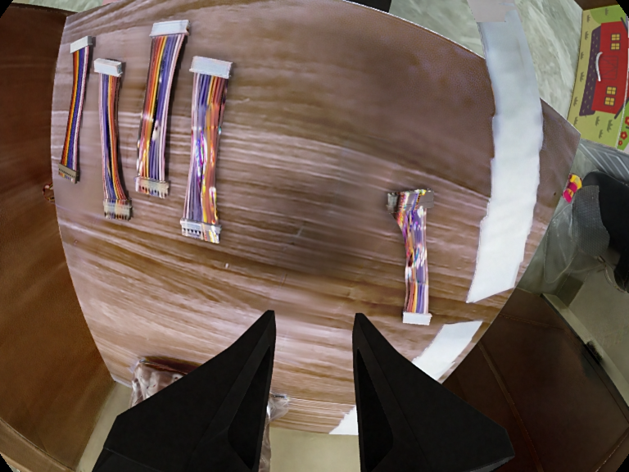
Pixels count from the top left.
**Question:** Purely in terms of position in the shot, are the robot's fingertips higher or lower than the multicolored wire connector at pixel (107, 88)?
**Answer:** The robot's fingertips are lower in the shot.

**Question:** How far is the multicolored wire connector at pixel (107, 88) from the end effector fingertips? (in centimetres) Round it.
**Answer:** Close to 19cm.

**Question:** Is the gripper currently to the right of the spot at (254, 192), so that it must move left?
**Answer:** Yes.

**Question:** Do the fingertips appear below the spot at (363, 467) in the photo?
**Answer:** No.

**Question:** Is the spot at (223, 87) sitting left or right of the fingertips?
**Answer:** I'd say left.

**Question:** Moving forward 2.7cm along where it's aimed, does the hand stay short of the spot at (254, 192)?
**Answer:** Yes.

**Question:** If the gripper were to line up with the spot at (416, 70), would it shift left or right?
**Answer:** The spot at (416, 70)? right.

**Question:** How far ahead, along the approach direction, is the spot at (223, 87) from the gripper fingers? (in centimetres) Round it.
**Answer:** Estimated 6cm.

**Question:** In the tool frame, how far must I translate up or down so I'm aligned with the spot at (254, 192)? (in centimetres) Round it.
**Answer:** It's 4cm up.

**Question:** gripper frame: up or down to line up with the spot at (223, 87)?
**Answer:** The gripper should go up.

